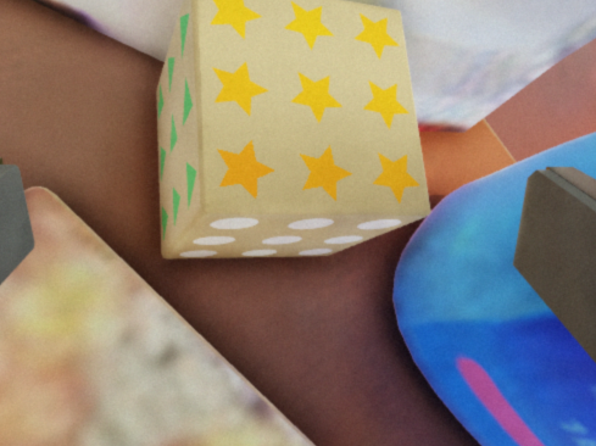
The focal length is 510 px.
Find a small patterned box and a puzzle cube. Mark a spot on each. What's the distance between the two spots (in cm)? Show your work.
Small patterned box: pixel (26, 434), depth: about 10.5 cm
Puzzle cube: pixel (269, 174), depth: about 10.1 cm
Difference in the image plane: about 7.4 cm
Depth difference = 10.5 - 10.1 = 0.4 cm
Distance = sqrt(difference in the image plane^2 + depth difference^2) = sqrt(7.4^2 + 0.4^2) = 7.4 cm
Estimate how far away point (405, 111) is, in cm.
11.7
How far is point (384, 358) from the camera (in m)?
0.16
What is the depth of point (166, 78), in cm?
13.5
